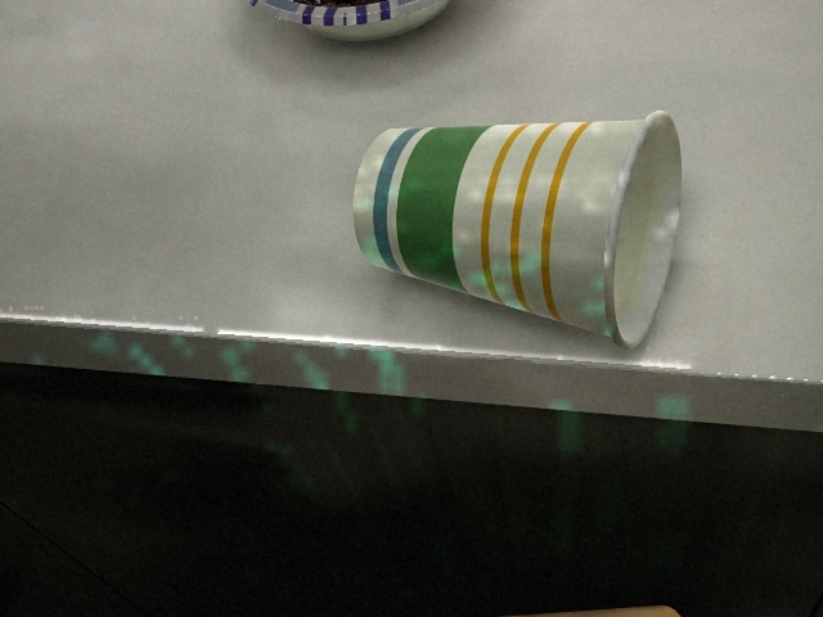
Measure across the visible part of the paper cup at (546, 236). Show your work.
Physical span ≈ 13.1 cm
Endpoints: (360, 249), (677, 227)
Span in the image = √((677 - 360)² + (249 - 227)²) = 318 px
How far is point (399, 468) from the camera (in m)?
0.501
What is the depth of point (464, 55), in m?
0.482
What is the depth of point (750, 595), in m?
0.574
